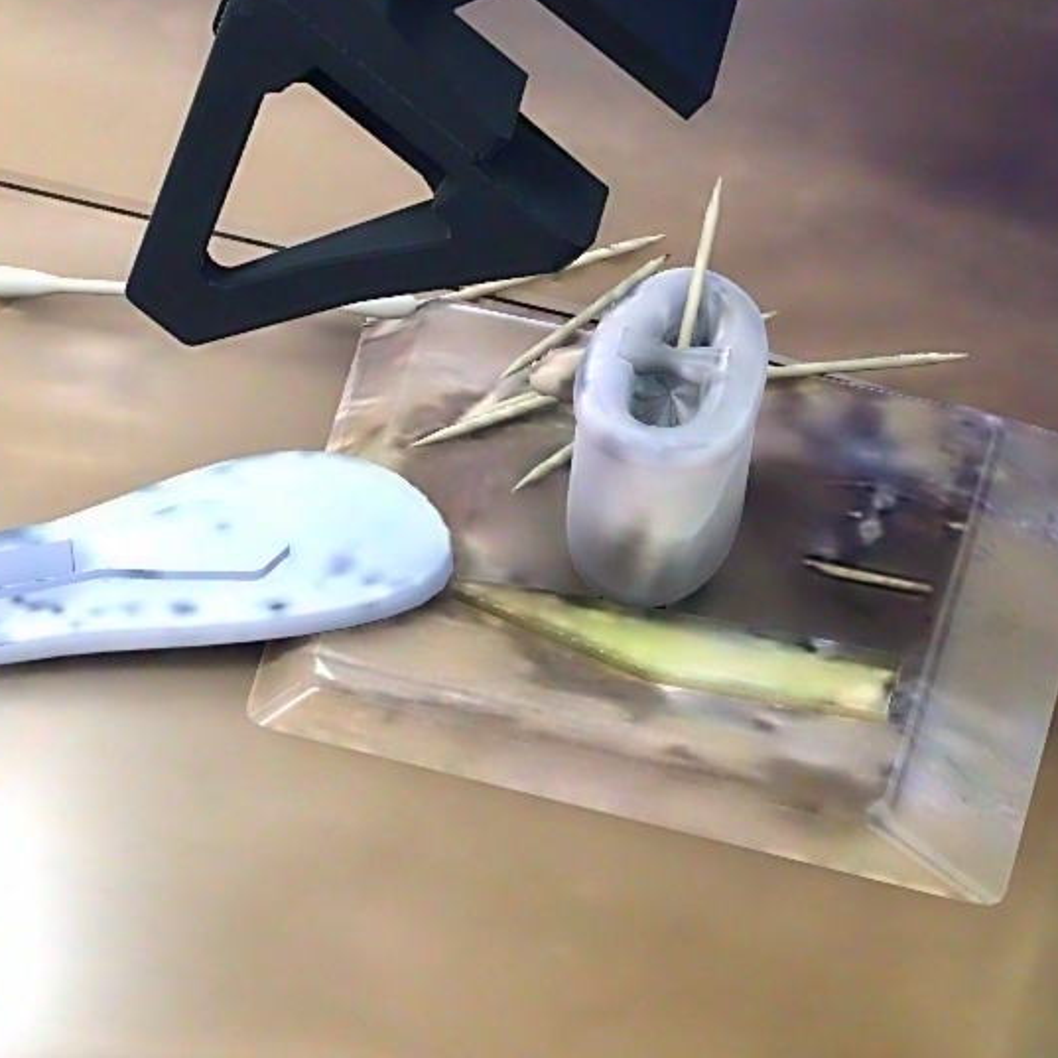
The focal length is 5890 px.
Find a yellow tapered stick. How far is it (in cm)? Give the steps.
Location: (777, 666)
Edge pixels: (488, 614), (896, 690)
Size in pixels = √((896 − 488)² + (690 − 614)²) = 415 px
Physical size ≈ 7.0 cm
Distance = focal length × physical size / size in pixels = 5890 × 7.0 / 415 = 99.3 cm
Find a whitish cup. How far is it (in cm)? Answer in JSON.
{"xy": [662, 402], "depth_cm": 101.1}
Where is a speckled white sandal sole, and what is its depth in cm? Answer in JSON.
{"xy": [209, 556], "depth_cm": 101.0}
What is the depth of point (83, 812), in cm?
97.4
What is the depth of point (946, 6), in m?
1.186
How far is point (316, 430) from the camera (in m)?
1.062
